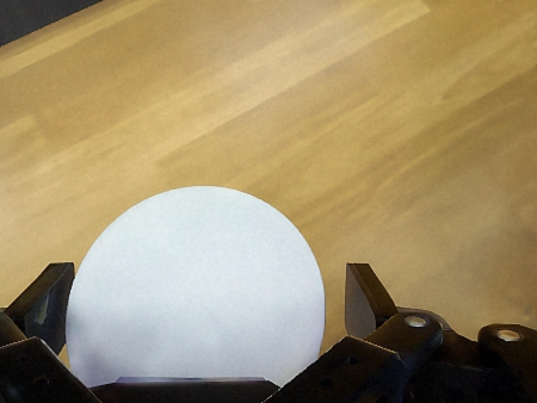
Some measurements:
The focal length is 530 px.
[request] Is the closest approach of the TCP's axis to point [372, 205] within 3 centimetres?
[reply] no
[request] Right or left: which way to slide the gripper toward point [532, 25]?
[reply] right
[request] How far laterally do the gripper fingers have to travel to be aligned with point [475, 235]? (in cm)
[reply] right by 11.5 centimetres
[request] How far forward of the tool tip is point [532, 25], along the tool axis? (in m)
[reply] 0.118 metres
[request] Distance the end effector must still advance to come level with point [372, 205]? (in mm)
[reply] 65 millimetres
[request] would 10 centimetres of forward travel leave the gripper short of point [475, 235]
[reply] no
